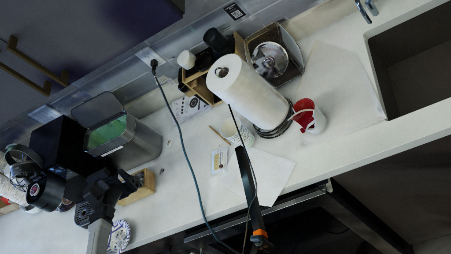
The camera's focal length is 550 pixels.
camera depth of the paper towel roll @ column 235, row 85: 174 cm
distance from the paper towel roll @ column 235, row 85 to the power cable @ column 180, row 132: 42 cm
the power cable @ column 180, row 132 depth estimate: 208 cm
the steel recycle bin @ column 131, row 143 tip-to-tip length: 36 cm
